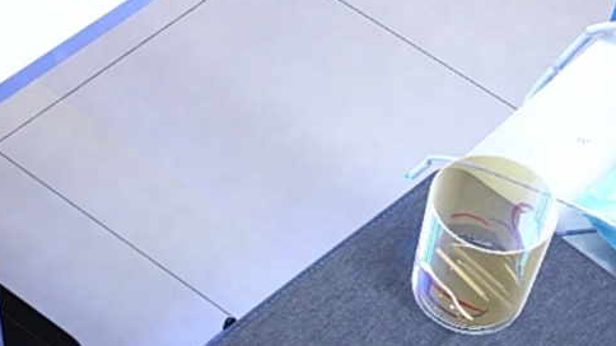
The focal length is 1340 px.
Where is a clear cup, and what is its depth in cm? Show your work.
Pixel: (503, 230)
Endpoints: (465, 333), (504, 156)
Size in pixels = √((504 − 465)² + (333 − 156)²) = 181 px
Actual size ≈ 11.3 cm
Distance from the camera = focal length × actual size ÷ size in pixels = 1340 × 11.3 ÷ 181 = 83.7 cm
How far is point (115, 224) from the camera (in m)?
1.801
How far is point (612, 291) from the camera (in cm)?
88.9
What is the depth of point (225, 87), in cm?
199.6
